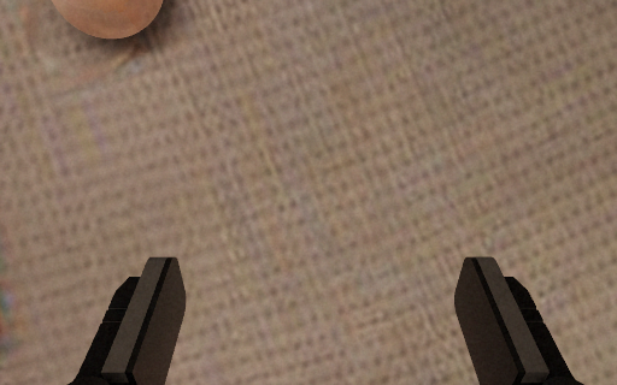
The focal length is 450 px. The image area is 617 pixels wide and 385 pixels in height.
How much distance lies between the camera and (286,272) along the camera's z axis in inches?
10.44

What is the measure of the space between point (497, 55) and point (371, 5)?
8.2 centimetres

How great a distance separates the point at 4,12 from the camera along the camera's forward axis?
270mm

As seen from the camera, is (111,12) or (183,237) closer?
(111,12)

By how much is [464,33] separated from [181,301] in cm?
23.0

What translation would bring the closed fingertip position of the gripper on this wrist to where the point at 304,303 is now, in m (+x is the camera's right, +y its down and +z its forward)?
(-0.006, 0.044, 0.131)

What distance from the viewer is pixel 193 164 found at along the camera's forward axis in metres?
0.27

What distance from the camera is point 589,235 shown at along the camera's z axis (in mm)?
266

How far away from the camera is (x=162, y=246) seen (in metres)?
0.27

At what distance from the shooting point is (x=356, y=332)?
26.4cm

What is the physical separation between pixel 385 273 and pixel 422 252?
0.03 m

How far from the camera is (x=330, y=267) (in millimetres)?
265

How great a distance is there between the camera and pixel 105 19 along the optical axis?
23.7 cm

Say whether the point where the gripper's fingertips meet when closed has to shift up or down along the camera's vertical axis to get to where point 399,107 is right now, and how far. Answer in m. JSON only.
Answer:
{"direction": "up", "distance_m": 0.073}

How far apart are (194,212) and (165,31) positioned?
0.363ft

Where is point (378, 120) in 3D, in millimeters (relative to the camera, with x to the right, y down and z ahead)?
(42, -43, 268)

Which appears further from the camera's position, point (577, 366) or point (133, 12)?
point (577, 366)

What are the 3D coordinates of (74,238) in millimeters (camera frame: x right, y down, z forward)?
(-140, 28, 266)

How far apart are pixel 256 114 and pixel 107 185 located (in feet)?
0.32

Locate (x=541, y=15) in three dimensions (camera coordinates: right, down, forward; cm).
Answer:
(14.1, -10.8, 26.9)

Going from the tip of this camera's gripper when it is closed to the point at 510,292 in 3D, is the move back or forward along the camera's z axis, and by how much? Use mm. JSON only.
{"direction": "back", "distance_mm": 22}

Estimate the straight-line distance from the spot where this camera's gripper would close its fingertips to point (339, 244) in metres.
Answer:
0.13

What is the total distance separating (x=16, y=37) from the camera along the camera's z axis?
10.60 inches

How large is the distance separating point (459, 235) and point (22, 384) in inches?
10.79
